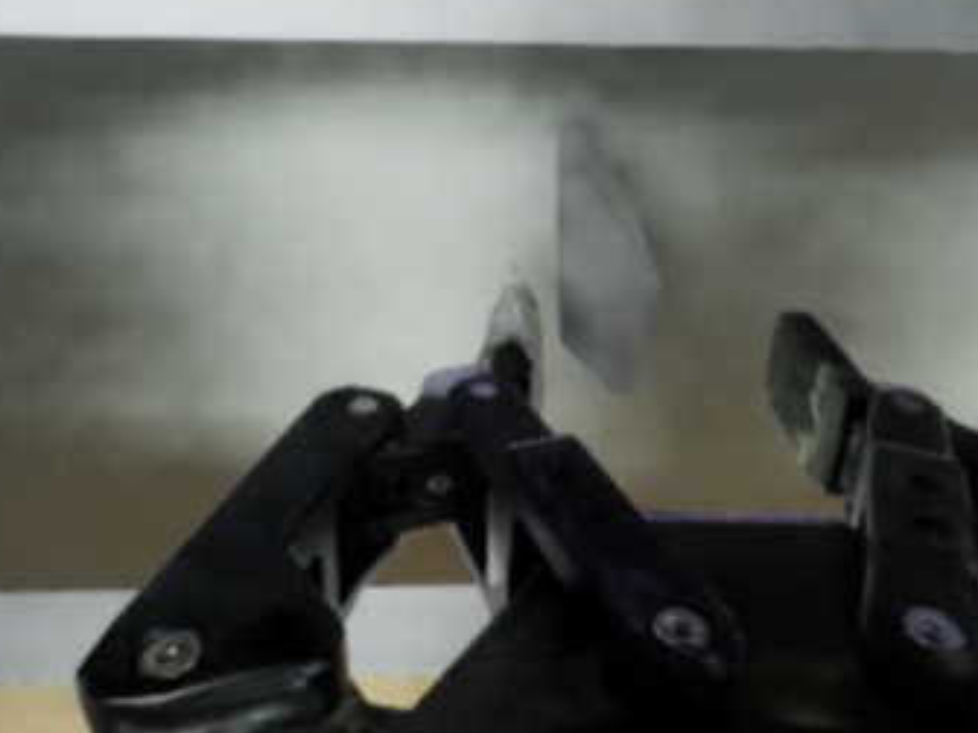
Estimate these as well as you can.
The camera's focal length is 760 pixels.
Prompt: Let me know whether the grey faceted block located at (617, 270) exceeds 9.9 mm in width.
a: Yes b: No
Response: a

